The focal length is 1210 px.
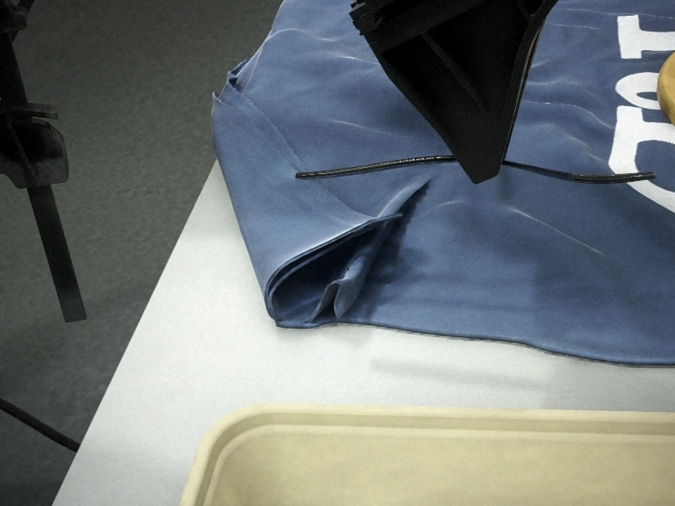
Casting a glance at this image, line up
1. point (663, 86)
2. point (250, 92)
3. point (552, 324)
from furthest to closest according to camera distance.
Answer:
1. point (250, 92)
2. point (663, 86)
3. point (552, 324)

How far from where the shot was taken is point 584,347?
55.7 cm

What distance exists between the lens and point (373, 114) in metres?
0.754

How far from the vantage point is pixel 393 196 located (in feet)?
2.210

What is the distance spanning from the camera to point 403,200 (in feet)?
2.142

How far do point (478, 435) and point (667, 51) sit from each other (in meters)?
0.417

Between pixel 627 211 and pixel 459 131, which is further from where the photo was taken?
pixel 627 211

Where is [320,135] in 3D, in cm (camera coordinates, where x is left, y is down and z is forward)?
(1.0, -7.2, 74.0)

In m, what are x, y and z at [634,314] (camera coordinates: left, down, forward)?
(-0.140, 0.029, 0.570)

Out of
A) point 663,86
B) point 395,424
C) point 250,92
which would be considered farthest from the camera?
point 250,92

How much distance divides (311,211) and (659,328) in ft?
0.639

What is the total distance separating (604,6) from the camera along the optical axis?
855mm

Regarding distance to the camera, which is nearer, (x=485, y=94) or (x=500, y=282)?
(x=485, y=94)

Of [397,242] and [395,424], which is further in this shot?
[397,242]

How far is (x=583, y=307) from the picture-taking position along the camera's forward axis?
0.583 metres

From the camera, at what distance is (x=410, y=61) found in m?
0.499

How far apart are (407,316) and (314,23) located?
35.4 cm

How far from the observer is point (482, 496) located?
469 mm

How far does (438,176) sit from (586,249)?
0.115 meters

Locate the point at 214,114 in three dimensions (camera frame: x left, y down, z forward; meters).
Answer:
(0.079, -0.088, 0.771)

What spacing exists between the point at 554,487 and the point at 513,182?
9.93 inches

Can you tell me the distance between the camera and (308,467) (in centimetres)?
47.8

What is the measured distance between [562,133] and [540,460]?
0.980 ft
